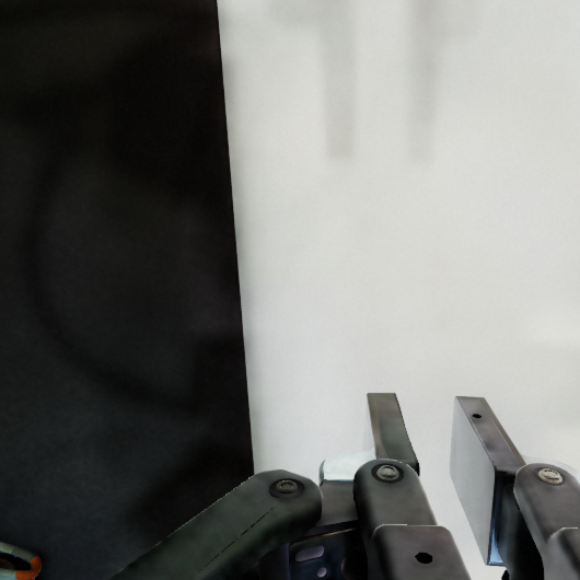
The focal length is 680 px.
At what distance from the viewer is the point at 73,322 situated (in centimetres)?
23.2

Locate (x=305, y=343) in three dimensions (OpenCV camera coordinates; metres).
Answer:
(0.006, 0.018, 0.235)

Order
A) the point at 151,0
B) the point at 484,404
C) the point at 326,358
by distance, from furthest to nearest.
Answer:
the point at 326,358 → the point at 151,0 → the point at 484,404

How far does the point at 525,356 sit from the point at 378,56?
114mm

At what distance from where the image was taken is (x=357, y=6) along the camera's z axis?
210 millimetres

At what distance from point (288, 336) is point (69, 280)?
7.5 centimetres

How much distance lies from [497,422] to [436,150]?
0.102 meters

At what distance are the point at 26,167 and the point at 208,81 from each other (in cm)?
6.4

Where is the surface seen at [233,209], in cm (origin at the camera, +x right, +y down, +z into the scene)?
(-1.8, -2.7, 22.3)

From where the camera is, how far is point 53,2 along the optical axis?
0.209 m

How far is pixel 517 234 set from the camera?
0.225 meters

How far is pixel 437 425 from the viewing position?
0.791 ft

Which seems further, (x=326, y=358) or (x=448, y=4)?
(x=326, y=358)

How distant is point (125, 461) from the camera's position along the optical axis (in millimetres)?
243

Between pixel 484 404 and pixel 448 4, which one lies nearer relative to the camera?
pixel 484 404

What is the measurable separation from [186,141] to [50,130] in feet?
0.140

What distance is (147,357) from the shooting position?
234mm

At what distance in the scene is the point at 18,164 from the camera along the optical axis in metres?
0.220

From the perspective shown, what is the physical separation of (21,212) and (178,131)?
2.27 inches

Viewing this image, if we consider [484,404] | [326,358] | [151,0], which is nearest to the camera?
[484,404]

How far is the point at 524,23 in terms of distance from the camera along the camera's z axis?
21.0 centimetres

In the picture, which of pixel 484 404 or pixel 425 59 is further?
pixel 425 59

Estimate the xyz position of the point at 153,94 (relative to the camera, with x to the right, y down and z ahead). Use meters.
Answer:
(-0.043, -0.062, 0.214)
